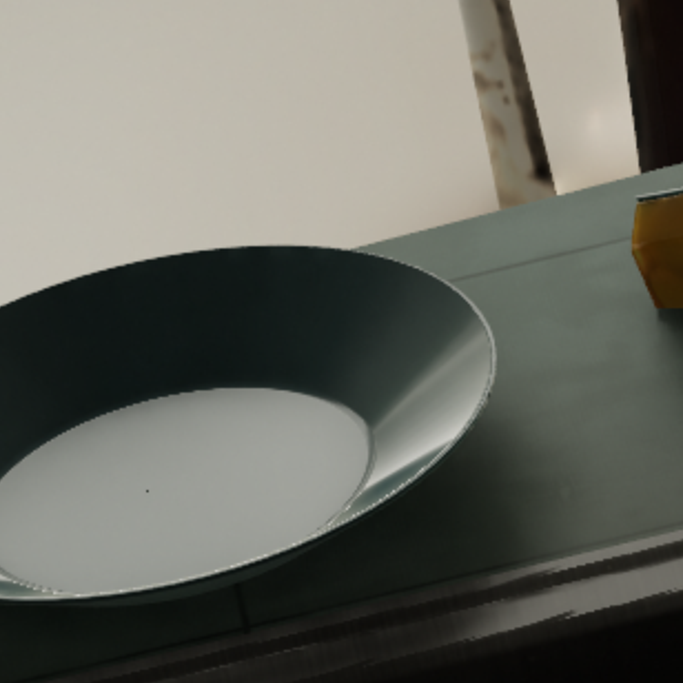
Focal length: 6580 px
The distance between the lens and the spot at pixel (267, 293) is 2.30 m.
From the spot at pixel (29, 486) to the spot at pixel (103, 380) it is 0.06 m.
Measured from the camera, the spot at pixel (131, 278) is 2.32 m away.
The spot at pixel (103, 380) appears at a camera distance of 2.30 m.
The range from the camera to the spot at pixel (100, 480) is 2.25 m.
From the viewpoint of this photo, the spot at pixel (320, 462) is 2.23 m away.
